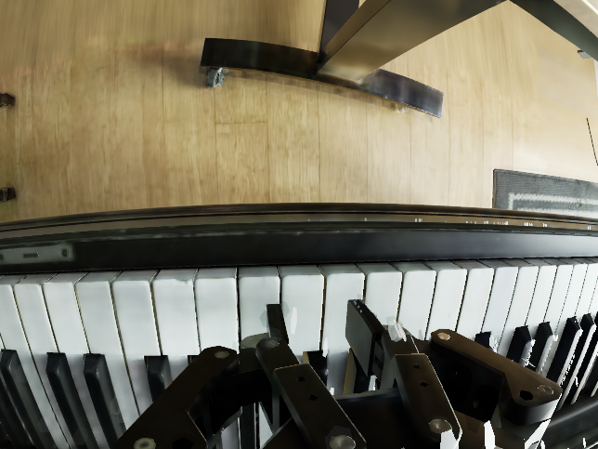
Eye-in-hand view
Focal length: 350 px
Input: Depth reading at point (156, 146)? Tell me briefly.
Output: Depth: 858 millimetres.
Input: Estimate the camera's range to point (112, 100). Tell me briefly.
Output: Depth: 816 millimetres.
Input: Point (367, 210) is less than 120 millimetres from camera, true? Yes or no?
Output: No.
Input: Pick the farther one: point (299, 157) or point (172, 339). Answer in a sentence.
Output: I'd go with point (299, 157).
